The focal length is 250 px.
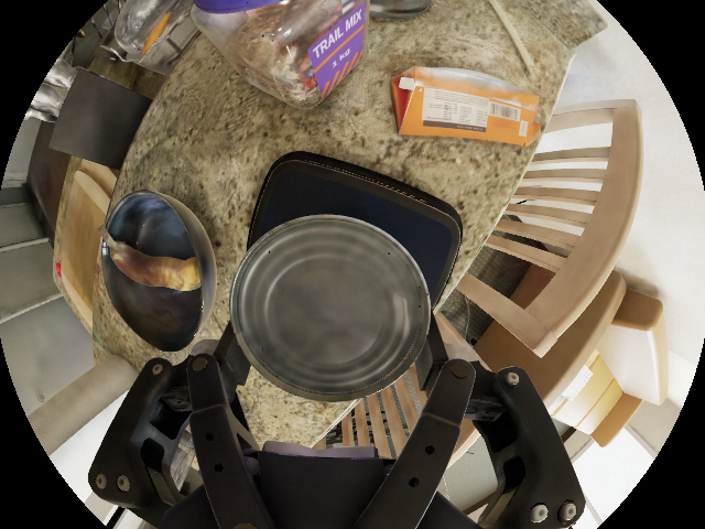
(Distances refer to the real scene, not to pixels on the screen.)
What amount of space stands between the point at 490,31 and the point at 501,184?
0.240 metres

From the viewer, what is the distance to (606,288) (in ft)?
2.013

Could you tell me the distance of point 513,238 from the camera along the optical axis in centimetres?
121.2

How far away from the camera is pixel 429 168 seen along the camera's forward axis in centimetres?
24.6

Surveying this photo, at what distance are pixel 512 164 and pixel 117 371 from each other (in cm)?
70.0

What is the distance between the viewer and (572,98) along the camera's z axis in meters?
0.292

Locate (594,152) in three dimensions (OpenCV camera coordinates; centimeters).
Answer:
(41.6, -19.2, 24.9)

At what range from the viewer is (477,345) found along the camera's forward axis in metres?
1.220

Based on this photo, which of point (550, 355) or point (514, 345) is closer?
point (550, 355)

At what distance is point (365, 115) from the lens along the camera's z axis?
235mm

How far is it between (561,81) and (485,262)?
114.7 cm

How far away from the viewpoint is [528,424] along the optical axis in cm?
4.8

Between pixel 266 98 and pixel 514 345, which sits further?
pixel 514 345

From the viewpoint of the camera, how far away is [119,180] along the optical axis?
0.802ft

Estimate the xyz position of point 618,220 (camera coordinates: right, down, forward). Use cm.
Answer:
(35.4, -5.8, 18.8)

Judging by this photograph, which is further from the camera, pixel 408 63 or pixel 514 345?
pixel 514 345

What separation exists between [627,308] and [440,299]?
3.326 ft
